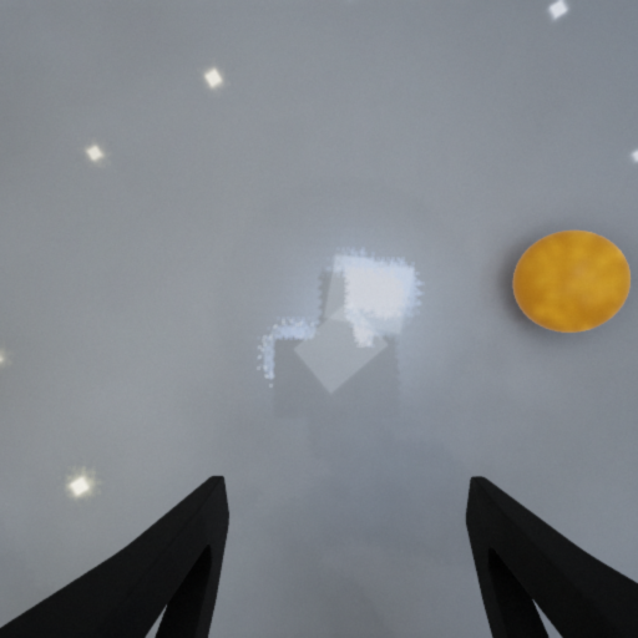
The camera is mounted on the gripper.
closer to camera: the spot at pixel (627, 280) or the spot at pixel (609, 575)? Reply in plain English. -> Pretty sure it's the spot at pixel (609, 575).
How far away from the viewer does the spot at pixel (575, 274) sit? Reply in plain English. -> Depth: 155 mm.
Identify the one closer to the camera: the spot at pixel (566, 568) or the spot at pixel (577, 236). Reply in plain English. -> Going with the spot at pixel (566, 568).
